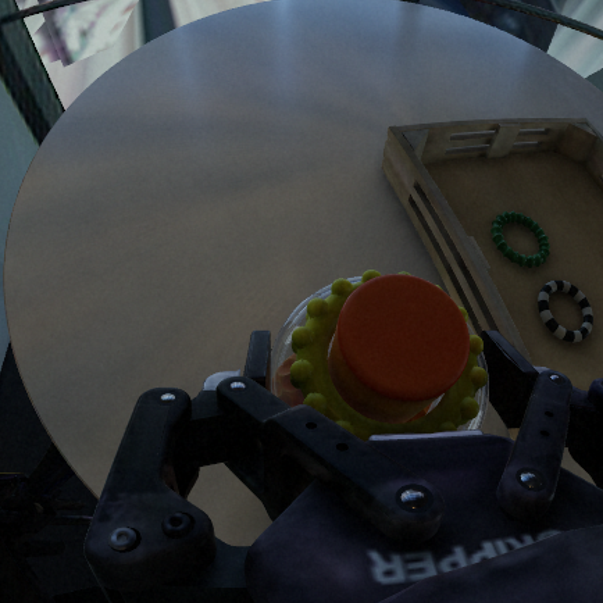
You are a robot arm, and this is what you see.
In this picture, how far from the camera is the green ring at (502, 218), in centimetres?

Around 37.9cm.

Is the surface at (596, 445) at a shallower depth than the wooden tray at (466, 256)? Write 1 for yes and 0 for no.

1

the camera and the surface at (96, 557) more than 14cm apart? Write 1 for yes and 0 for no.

0

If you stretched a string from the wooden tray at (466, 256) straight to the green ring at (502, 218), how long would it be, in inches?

Best guess: 4.2in.

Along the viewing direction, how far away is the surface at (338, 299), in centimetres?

I'd say 14.5cm.

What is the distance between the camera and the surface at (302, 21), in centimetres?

Approximately 59.6cm.

